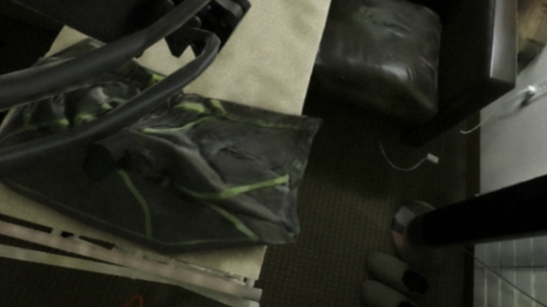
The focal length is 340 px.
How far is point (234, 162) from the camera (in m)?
0.420
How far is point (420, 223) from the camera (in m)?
1.381
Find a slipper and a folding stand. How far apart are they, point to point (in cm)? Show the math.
Slipper: pixel (381, 268), depth ≈ 139.6 cm
Folding stand: pixel (194, 282), depth ≈ 39.5 cm
Difference across the image ≈ 59.0 cm
Depth difference = 139.6 - 39.5 = 100.1 cm
Total distance = sqrt(difference across the image^2 + depth difference^2) = sqrt(59.0^2 + 100.1^2) = 116.2 cm
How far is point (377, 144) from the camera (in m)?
1.673
